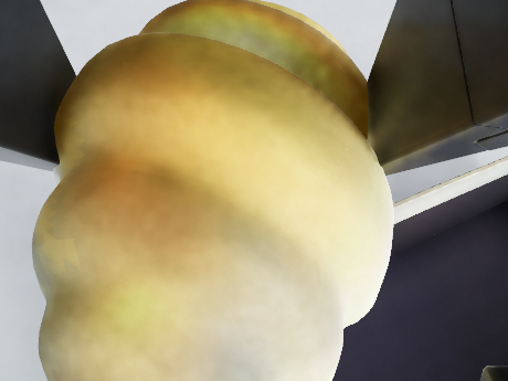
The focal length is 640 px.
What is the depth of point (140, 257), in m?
0.088
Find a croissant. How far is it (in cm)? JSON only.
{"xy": [161, 302], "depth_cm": 8.9}
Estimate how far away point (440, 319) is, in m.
0.310
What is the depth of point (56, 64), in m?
0.110
